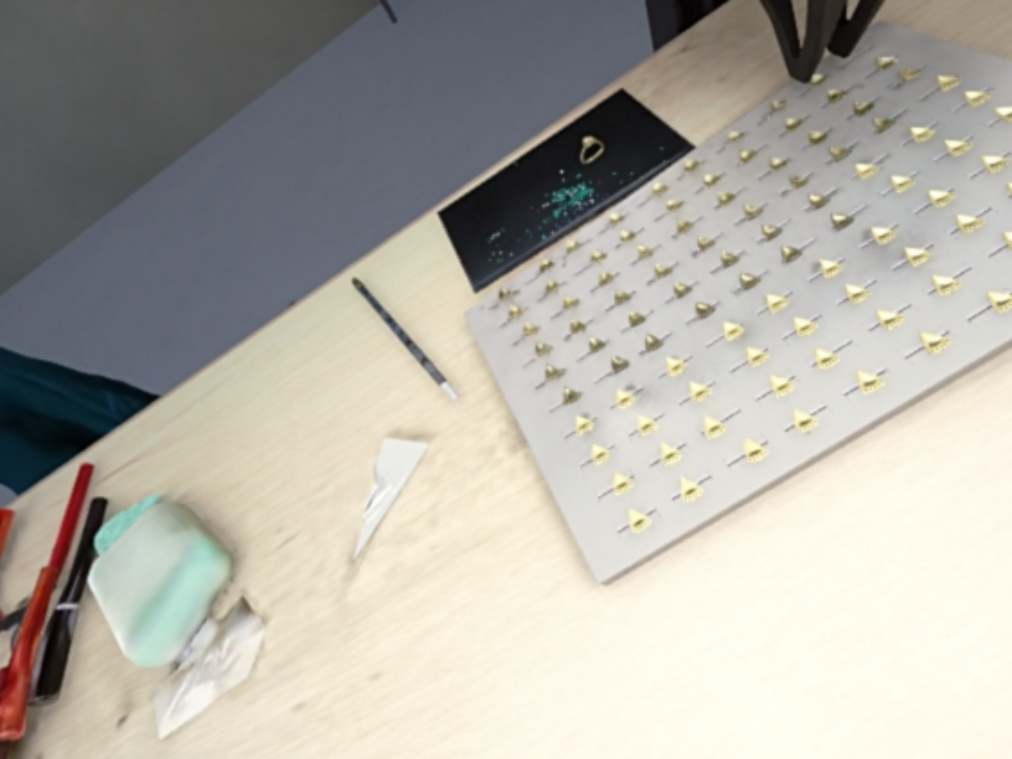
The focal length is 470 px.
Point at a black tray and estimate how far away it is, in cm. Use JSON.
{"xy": [520, 209], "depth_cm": 35.4}
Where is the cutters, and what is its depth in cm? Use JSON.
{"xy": [4, 714], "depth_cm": 29.9}
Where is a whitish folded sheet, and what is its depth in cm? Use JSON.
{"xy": [225, 660], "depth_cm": 27.8}
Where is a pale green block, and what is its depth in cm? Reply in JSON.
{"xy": [173, 544], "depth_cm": 29.9}
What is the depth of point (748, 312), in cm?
23.5
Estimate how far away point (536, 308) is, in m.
0.292
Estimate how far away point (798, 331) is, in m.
0.218
